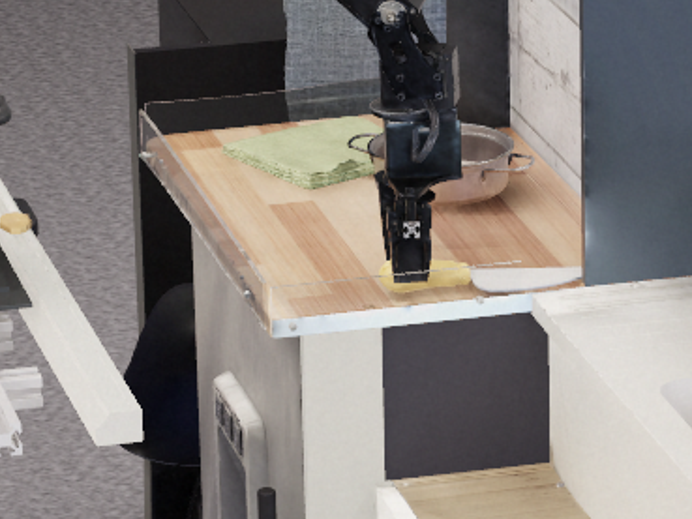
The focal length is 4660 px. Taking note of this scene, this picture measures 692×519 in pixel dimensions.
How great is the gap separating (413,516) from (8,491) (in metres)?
1.405

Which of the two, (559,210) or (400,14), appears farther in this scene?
(559,210)

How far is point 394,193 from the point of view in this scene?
2941 mm

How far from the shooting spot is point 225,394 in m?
3.099

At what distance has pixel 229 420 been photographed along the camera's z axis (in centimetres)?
308.4

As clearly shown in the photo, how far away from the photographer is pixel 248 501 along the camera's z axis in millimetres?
3059

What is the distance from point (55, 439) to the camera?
14.322 ft

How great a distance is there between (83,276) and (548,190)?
173.7cm

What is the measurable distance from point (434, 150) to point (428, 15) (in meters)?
0.415

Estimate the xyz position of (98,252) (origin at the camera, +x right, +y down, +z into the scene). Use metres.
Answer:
(-0.259, -0.008, 4.877)

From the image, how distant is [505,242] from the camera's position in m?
3.016

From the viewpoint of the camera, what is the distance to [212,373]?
319.8 cm

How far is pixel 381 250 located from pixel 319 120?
287 mm

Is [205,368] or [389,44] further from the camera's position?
[205,368]

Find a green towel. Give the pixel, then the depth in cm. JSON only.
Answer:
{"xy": [282, 150], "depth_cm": 318.8}

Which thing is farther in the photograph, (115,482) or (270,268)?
(115,482)

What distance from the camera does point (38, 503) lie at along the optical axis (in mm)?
4215

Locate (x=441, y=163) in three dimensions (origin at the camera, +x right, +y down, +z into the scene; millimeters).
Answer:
(59, -59, 2900)
